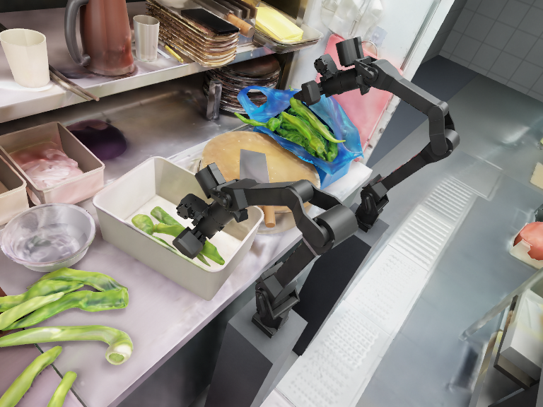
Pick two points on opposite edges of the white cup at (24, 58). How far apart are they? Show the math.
Actual span ≈ 11.7 cm
Edges: (21, 29), (27, 87)
Span in the image = √((27 − 21)² + (87 − 29)²) = 58 px
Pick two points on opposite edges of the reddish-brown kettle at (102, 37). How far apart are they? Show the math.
Actual span ≈ 13.9 cm
Edges: (65, 37), (131, 37)
Span in the image = 131 − 65 = 66 px
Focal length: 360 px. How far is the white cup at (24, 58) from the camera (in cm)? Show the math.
Distance = focal length × actual span / span in the image = 360 × 11.7 / 58 = 72.6 cm
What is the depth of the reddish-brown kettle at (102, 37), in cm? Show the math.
Distance = focal length × actual span / span in the image = 360 × 13.9 / 66 = 75.8 cm
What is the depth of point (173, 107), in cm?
139.1
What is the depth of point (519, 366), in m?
1.364
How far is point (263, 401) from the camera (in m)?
1.517
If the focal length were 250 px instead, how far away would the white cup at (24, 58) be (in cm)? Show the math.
Distance = focal length × actual span / span in the image = 250 × 11.7 / 58 = 50.4 cm
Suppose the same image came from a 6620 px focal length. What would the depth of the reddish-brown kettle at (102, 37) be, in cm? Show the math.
Distance = focal length × actual span / span in the image = 6620 × 13.9 / 66 = 1394.2 cm
